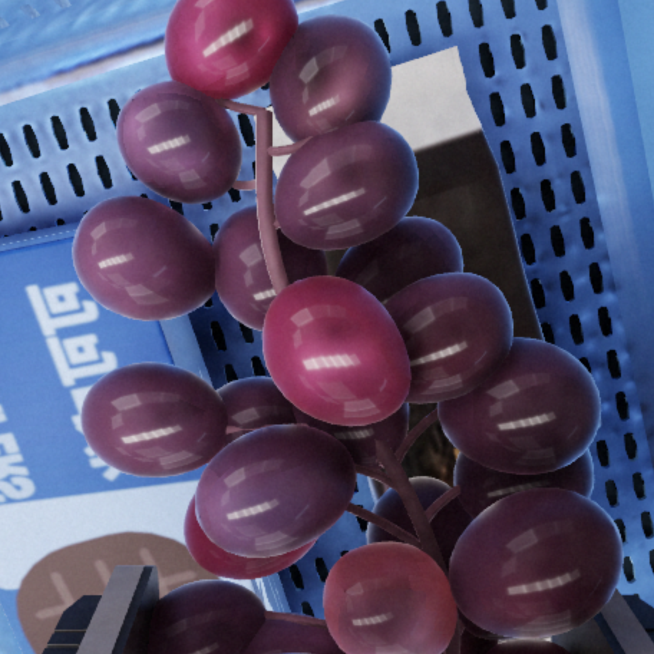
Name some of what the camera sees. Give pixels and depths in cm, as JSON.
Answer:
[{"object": "red grapes", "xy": [346, 191], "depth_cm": 11.7}]

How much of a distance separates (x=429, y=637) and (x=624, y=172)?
13.9 centimetres

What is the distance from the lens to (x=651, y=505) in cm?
23.4

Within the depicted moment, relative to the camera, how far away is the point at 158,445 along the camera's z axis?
0.13 meters

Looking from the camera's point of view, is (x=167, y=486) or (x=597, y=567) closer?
(x=597, y=567)

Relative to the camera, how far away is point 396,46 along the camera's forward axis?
0.20 metres

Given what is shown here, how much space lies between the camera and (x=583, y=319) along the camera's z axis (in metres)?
0.22

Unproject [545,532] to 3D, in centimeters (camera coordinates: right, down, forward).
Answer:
(2.8, 2.6, 10.9)

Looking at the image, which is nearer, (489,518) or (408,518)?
(489,518)

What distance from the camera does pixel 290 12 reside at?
123mm

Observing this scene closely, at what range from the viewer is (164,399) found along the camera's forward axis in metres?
0.13

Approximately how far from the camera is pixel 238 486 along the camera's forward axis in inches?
4.44

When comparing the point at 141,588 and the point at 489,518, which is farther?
the point at 141,588

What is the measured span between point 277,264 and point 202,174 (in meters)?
0.02

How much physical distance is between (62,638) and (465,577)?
0.210 feet

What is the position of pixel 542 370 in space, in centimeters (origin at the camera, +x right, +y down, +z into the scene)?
(3.1, 0.6, 12.1)

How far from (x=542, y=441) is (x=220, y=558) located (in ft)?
0.17

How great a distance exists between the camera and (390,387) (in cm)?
11.3
